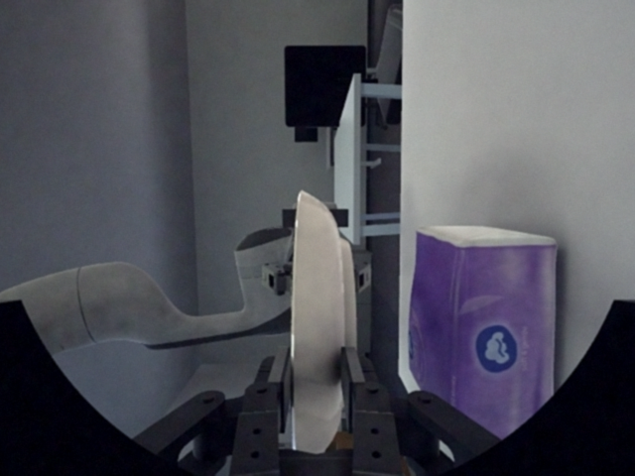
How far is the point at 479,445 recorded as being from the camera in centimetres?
9.5

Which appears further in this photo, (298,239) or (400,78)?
(400,78)

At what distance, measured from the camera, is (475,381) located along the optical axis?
186mm

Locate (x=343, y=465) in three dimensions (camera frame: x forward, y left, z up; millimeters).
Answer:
(89, -7, -62)

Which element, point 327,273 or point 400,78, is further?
point 400,78

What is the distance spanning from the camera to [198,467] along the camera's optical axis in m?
0.112

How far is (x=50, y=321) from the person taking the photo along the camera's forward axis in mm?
404

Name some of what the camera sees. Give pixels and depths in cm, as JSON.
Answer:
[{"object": "white plate", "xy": [333, 321], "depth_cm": 16.4}]

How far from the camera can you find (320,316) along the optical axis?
158mm

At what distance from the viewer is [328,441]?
183 millimetres

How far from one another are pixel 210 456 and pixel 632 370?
133mm

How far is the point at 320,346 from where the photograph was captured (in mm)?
156

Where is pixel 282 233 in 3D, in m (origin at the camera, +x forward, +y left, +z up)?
(0.541, 0.058, 0.007)

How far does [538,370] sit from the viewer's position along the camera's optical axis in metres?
0.189

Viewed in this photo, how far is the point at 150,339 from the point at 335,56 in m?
1.805

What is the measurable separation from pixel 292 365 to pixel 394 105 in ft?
5.163

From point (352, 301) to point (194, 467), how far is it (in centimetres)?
10.6

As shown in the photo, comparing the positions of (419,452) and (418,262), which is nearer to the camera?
(419,452)
